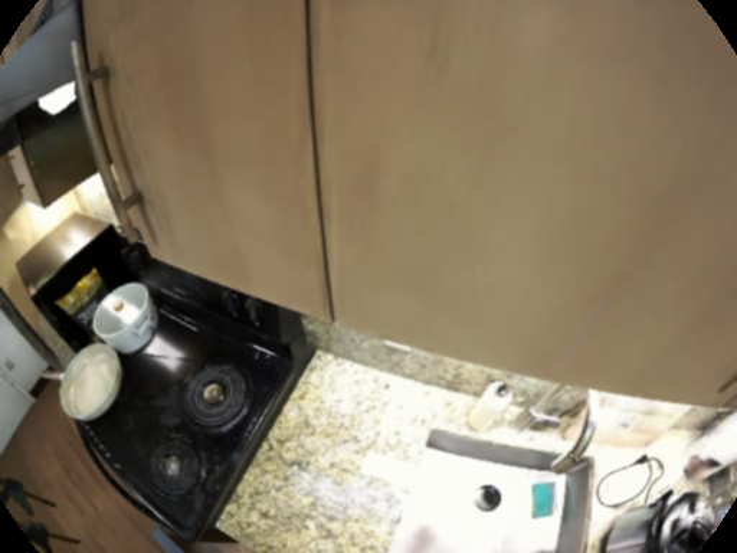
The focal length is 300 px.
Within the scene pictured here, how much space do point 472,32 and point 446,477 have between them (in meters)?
0.935

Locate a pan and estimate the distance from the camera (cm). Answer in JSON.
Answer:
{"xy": [94, 372], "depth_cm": 66.2}

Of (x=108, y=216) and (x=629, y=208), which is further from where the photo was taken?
(x=108, y=216)

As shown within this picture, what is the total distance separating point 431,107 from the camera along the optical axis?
0.104 m

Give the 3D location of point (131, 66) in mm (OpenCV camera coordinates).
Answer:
(-175, -155, 129)

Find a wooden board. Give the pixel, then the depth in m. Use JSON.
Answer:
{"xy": [642, 426], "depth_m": 0.511}

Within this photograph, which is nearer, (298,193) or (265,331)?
(298,193)

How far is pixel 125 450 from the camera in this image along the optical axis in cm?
52.2

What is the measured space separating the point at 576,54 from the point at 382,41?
75 mm

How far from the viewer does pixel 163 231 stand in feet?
0.794

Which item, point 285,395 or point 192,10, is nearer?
point 192,10

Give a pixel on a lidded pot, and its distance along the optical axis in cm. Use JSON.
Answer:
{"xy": [110, 318], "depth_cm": 70.8}

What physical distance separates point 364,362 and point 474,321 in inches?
27.81

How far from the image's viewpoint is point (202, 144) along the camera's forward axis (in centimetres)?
15.7

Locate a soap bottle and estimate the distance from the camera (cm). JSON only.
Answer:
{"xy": [495, 399], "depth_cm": 57.0}

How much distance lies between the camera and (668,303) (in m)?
0.105

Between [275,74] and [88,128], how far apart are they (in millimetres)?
188

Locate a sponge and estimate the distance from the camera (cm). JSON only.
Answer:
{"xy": [539, 510], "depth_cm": 56.4}

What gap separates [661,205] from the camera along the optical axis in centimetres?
8.3

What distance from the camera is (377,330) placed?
209 mm

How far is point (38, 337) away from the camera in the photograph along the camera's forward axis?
913 millimetres

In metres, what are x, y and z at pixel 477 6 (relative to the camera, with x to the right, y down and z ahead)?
(0.039, -0.097, 0.070)
